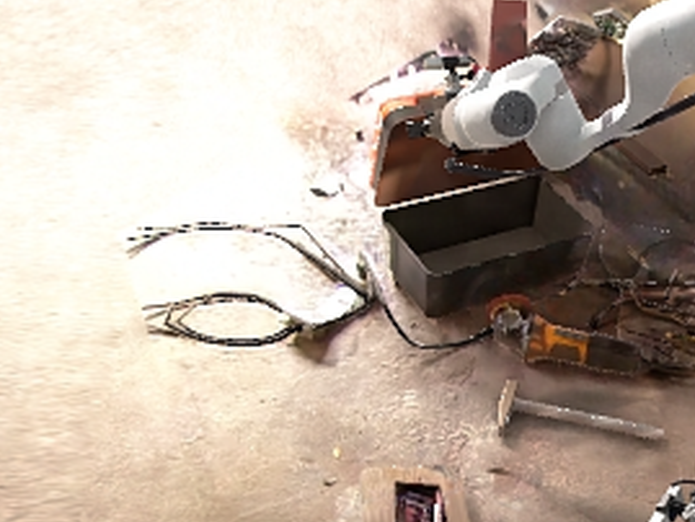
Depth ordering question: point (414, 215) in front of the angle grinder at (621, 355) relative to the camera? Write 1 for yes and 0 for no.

0

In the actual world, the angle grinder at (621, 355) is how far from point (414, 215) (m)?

My estimate is 0.51 m.

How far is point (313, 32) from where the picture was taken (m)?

About 2.83 m from the camera.

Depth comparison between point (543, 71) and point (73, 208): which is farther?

Looks like point (73, 208).

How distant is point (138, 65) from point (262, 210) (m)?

Around 0.77 m.

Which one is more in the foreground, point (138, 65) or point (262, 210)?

Should be point (262, 210).

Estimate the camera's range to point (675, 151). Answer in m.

It's roughly 2.30 m from the lens.

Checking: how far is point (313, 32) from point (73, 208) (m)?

Roughly 1.04 m.

